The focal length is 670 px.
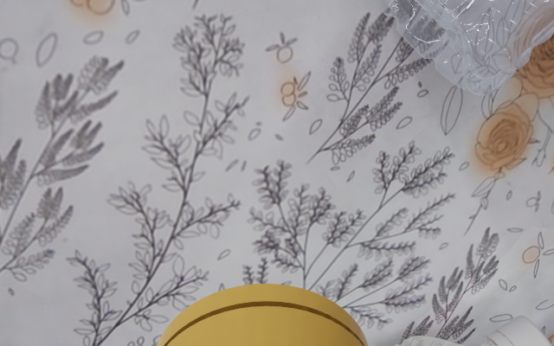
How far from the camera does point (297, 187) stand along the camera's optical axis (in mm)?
257

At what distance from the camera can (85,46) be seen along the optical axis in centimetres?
21.3

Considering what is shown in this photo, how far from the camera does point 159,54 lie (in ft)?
0.726

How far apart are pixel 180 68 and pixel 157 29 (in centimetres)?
1.5

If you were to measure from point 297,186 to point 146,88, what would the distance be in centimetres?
7.0

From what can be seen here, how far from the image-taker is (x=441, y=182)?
277 millimetres

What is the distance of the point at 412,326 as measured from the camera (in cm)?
30.5

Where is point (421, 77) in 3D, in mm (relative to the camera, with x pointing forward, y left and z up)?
(255, -55, 37)

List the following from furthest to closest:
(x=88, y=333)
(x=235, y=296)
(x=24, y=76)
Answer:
(x=88, y=333)
(x=24, y=76)
(x=235, y=296)

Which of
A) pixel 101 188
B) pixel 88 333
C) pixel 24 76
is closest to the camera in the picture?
pixel 24 76

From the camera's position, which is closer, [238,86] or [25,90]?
[25,90]

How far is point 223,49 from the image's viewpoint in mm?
227

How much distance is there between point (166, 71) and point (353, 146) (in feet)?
0.257

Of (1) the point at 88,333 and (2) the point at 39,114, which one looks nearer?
(2) the point at 39,114

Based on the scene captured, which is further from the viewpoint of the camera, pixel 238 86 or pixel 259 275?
pixel 259 275

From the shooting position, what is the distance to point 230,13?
0.223m

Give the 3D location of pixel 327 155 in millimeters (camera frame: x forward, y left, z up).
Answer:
(256, -19, 7)

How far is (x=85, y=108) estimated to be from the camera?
0.725ft

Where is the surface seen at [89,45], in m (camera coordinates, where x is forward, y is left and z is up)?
(0.213, 0.060, 0.041)

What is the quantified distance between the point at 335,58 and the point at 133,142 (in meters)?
0.078

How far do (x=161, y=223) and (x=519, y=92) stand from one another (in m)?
0.152

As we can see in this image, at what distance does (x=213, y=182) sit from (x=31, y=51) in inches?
3.03

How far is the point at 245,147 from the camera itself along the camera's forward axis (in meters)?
0.244
